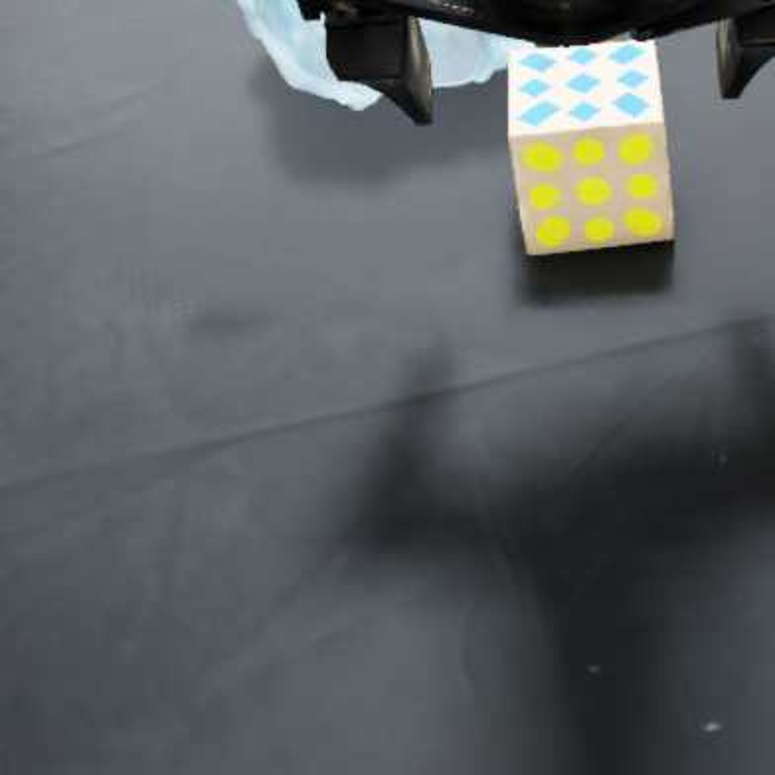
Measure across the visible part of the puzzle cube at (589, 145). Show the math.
True size ≈ 5.6 cm
Endpoints: (512, 154), (666, 138)
Size in the image = √((666 - 512)² + (154 - 138)²) = 155 px
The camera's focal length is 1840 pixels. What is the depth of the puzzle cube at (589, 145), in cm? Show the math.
Depth = focal length × true size / size in the image = 1840 × 5.6 / 155 = 66.5 cm
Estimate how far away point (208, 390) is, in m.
0.656
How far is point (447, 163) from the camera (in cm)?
74.7
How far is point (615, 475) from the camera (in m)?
0.612
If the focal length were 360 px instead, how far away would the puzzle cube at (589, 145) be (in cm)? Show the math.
Depth = focal length × true size / size in the image = 360 × 5.6 / 155 = 13.0 cm
